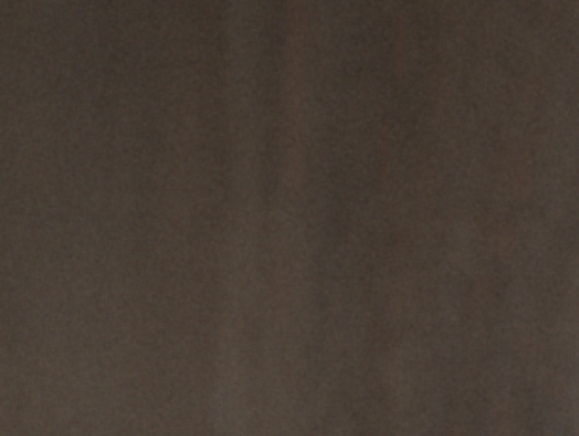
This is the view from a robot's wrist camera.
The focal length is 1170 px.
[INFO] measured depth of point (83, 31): 4.3 cm.
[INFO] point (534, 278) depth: 5.7 cm.
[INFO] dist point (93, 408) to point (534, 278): 2.2 cm.
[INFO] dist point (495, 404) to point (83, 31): 3.1 cm.
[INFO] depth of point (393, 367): 5.6 cm.
